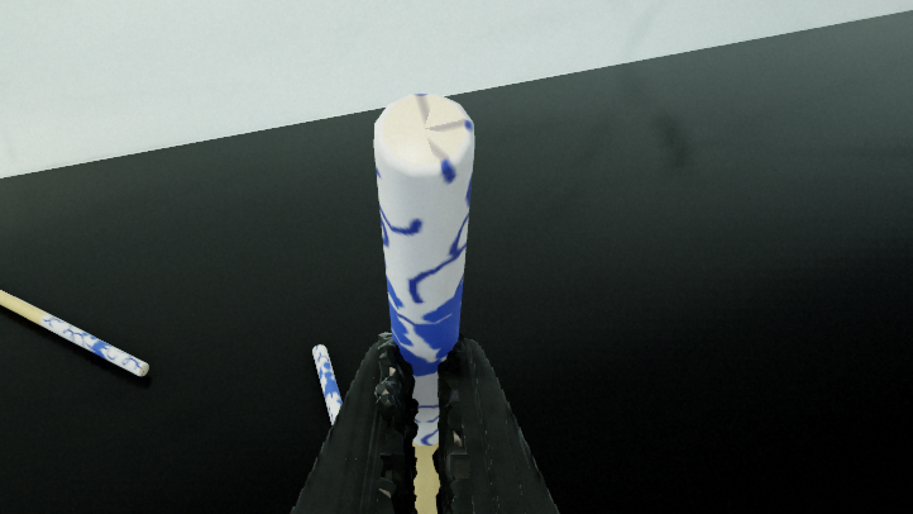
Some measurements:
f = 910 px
> distance from fingertips to the chopstick at x=30, y=313, in centimetres? Roughly is fine.
Around 43 cm, I'd say.
